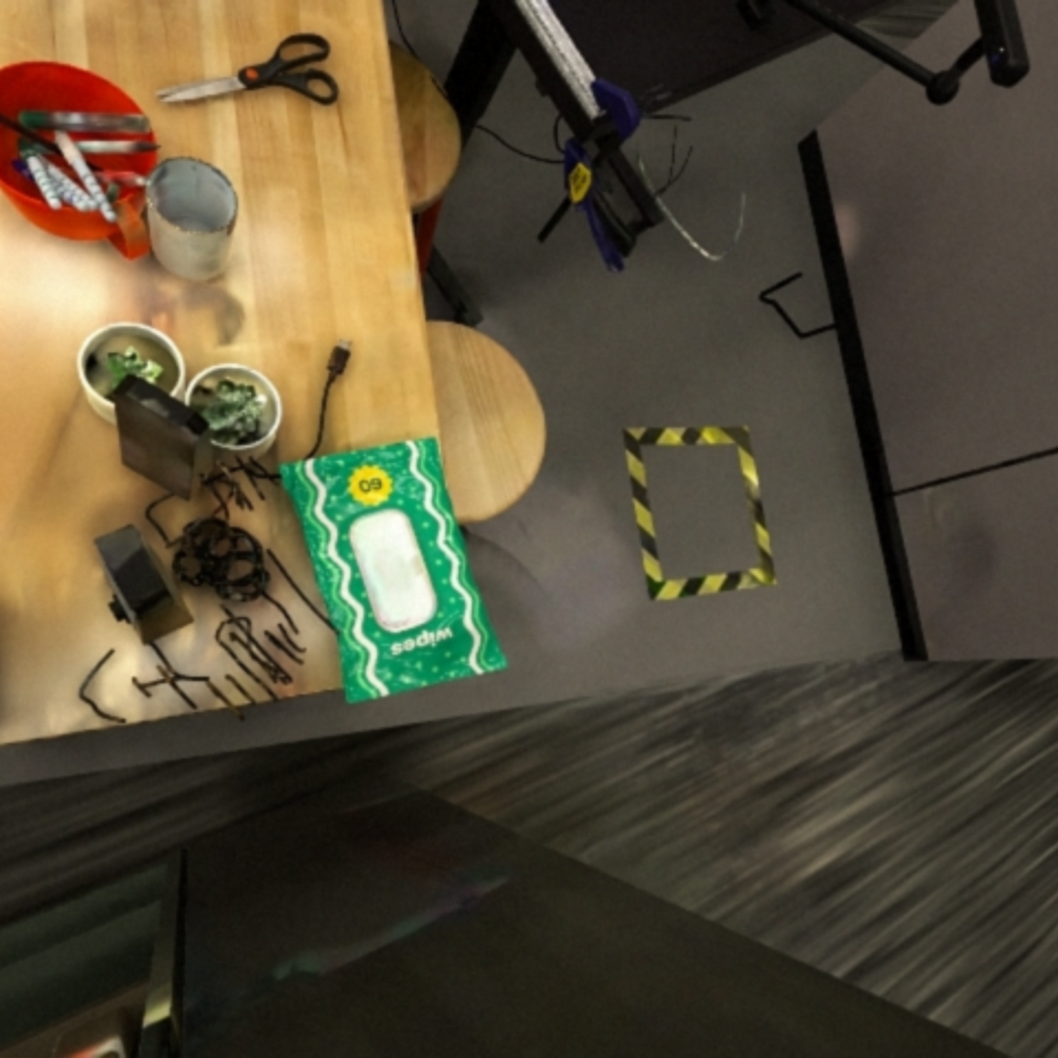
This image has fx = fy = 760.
What length does the grey cup have (cm)? 10.9 centimetres
